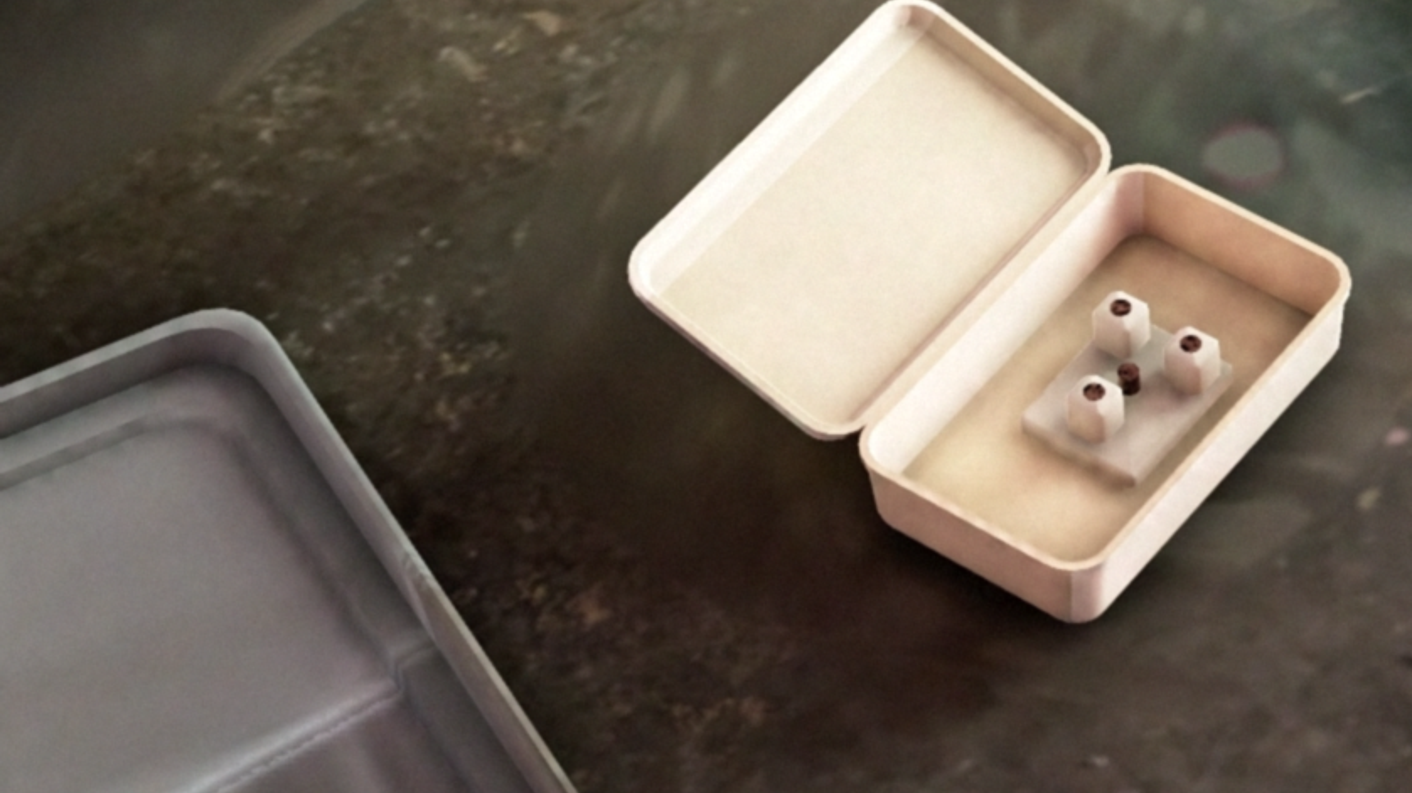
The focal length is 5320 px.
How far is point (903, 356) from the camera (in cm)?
111.0
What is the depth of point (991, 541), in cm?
107.6
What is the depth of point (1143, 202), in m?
1.144
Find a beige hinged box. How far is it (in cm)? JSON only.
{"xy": [986, 389], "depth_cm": 112.3}
